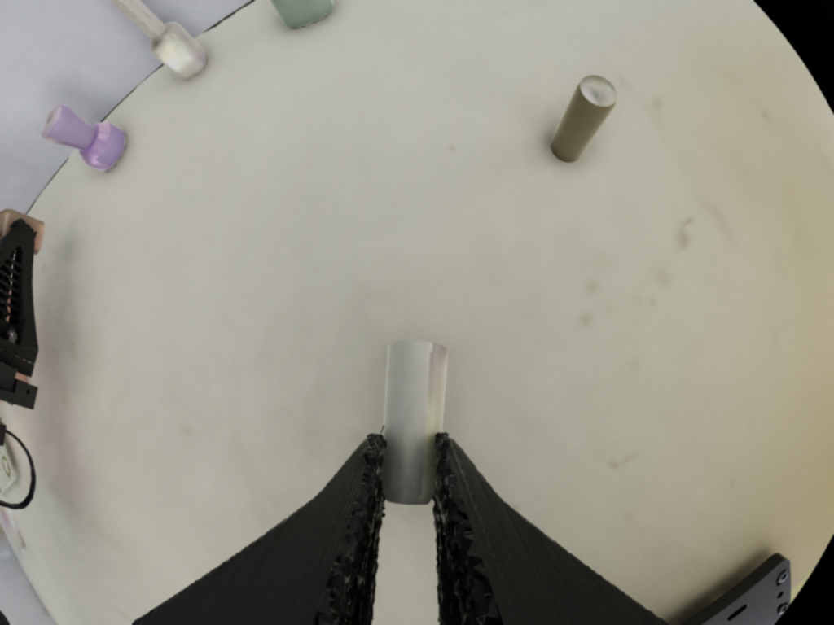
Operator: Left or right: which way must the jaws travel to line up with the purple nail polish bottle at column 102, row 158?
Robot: Left, that's it.
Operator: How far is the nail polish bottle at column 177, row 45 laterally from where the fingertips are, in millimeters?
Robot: It comes to 141 mm to the left.
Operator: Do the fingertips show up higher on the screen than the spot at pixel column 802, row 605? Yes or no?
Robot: Yes.
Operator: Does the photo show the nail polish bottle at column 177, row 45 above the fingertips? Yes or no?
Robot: Yes.
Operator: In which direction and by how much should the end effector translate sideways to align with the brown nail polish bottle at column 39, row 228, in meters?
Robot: My estimate is 0.235 m to the left.
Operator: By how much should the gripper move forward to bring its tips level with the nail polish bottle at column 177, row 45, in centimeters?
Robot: 13.6 cm along the approach axis.
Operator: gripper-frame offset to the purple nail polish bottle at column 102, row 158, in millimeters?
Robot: The gripper should go 206 mm to the left, 94 mm up and 131 mm forward.
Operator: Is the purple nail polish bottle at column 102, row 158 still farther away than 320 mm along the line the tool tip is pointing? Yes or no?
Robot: no
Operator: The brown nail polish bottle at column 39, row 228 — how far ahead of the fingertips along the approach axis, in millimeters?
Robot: 89 mm or so.
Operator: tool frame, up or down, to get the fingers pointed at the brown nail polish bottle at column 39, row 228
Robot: To aim directly at the brown nail polish bottle at column 39, row 228, the end effector must shift, in its own frame, up.
